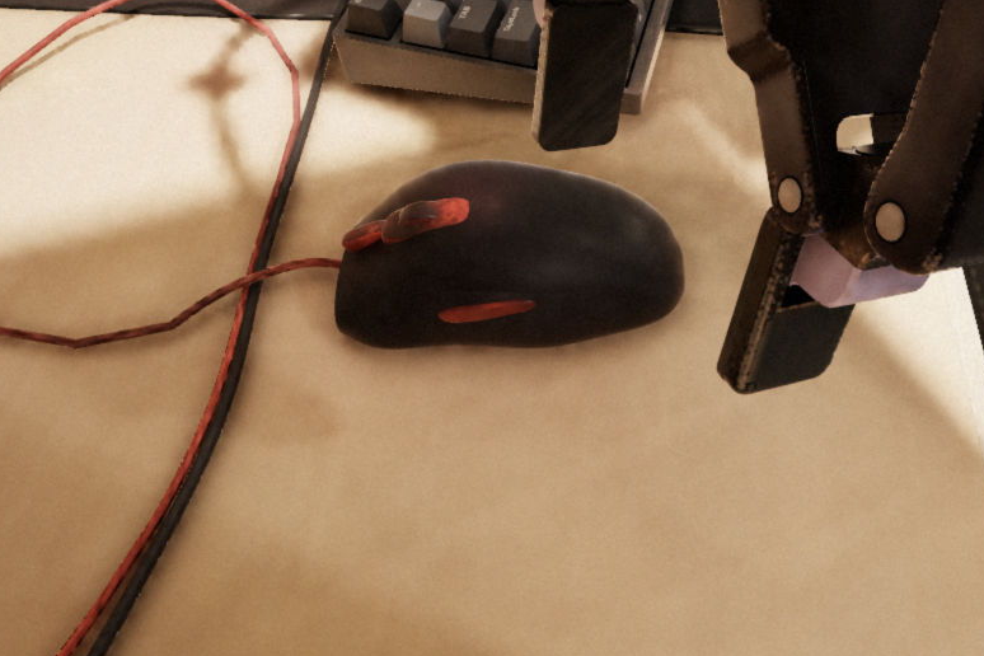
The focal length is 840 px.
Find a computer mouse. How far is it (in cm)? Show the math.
Pixel: (552, 265)
Edge pixels: (343, 255), (682, 252)
Apparent size = √((682 - 343)² + (255 - 252)²) = 339 px
True size ≈ 11.6 cm
Depth = focal length · true size / apparent size = 840 · 11.6 / 339 = 28.7 cm
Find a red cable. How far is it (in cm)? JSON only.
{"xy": [223, 291], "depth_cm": 29.9}
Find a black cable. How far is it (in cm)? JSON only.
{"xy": [215, 434], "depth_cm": 26.8}
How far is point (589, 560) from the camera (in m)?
0.24
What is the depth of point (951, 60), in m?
0.09
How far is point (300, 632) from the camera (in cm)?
23.4
